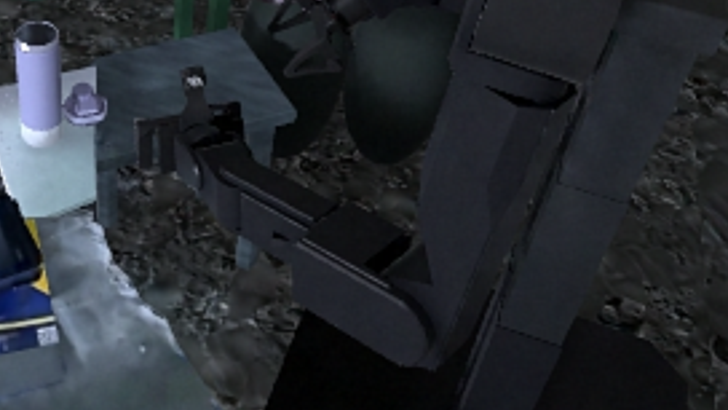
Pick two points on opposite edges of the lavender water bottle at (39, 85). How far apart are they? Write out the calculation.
Actual span ≈ 20.9 cm
Endpoints: (36, 21), (42, 146)
Span in the image = √((42 − 36)² + (146 − 21)²) = 125 px
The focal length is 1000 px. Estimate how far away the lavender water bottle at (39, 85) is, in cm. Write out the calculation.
Distance from the camera = focal length × actual span ÷ span in the image = 1000 × 20.9 ÷ 125 = 167.2 cm
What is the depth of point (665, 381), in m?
1.586
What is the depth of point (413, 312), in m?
0.939
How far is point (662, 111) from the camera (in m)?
0.962
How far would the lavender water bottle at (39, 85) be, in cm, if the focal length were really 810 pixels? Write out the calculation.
Distance from the camera = focal length × actual span ÷ span in the image = 810 × 20.9 ÷ 125 = 135.4 cm
